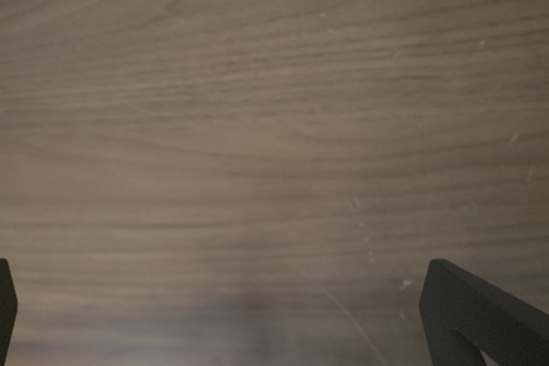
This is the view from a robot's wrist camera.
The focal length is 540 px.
Could you tell me how far to the left or right the point at (398,364) is from the fingers? Use centimetres. Use a full sentence. The off-center distance of the point at (398,364) from the gripper centerline is 6.8 centimetres to the right.
Determine the axial distance between the fingertips and the point at (72,233). Use centimetres. Use a full sentence. The point at (72,233) lies ahead of the gripper tips, along the gripper axis, by 10.9 centimetres.
Give the along-axis distance from the fingertip plane to the point at (398,364). Use centimetres. Use a full sentence. The fingertips would draw even with the point at (398,364) after a forward move of 5.1 centimetres.
Quick one: fingertip distance to the point at (120,64)? Use centimetres. Use a full sentence. The gap from the gripper tips to the point at (120,64) is around 17.2 centimetres.
Give the horizontal offset in the image from the fingertips to the point at (72,233). Use centimetres. Use a full sentence. The lateral shift required before the jaws line up with the point at (72,233) is 6.6 centimetres to the left.
